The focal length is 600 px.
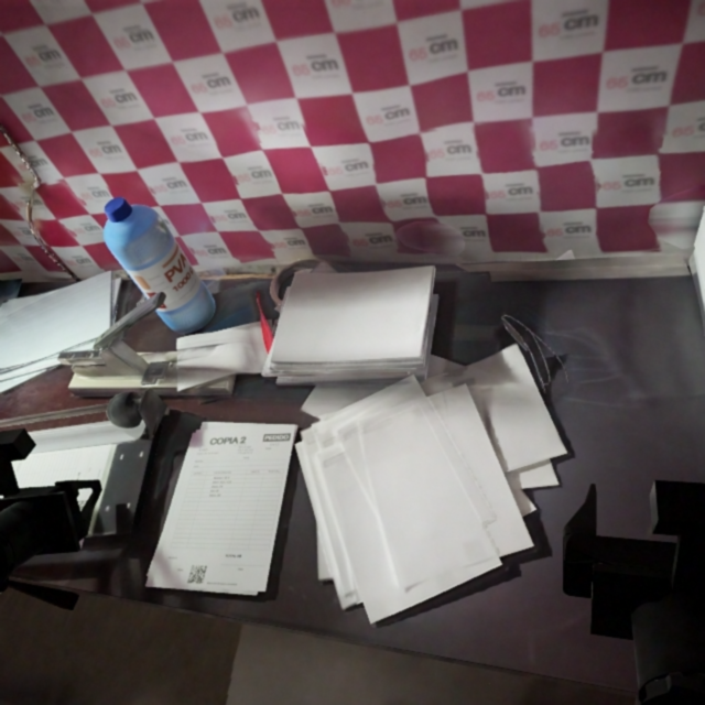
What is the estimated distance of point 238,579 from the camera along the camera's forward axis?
643mm

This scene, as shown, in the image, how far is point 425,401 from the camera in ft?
2.310

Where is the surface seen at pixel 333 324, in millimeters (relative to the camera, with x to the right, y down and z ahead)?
(-25, -36, 772)

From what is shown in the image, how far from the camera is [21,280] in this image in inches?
42.20

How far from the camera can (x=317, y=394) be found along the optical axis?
0.766 metres

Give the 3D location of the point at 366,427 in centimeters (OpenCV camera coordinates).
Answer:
(1.6, 8.9, 70.7)

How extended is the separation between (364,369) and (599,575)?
41.8 cm

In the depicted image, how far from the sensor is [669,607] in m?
0.344

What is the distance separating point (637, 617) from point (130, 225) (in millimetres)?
676

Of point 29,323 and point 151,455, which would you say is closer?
point 151,455

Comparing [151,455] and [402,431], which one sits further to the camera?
[151,455]

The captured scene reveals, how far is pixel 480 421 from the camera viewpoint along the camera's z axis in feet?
2.205

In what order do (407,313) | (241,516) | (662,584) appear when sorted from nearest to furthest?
(662,584), (241,516), (407,313)

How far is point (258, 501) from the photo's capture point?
693 millimetres

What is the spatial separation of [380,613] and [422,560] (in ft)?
0.214

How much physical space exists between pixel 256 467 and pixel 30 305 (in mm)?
546

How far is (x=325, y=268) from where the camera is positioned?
875 millimetres
